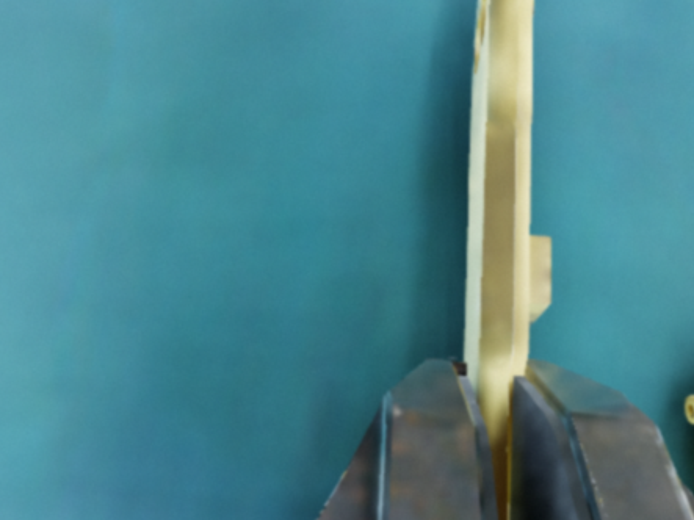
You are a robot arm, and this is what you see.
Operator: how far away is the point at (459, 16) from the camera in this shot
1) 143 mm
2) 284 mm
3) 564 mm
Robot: 1) 143 mm
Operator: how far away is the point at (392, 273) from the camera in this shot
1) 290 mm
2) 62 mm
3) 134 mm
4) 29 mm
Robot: 3) 134 mm
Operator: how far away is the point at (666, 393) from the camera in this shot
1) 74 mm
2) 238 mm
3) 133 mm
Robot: 3) 133 mm
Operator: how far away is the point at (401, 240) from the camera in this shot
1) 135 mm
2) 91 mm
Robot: 1) 135 mm
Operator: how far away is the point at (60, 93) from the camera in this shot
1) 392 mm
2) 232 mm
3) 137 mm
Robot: 3) 137 mm
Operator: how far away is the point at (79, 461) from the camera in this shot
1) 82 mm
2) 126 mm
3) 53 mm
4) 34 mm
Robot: 2) 126 mm
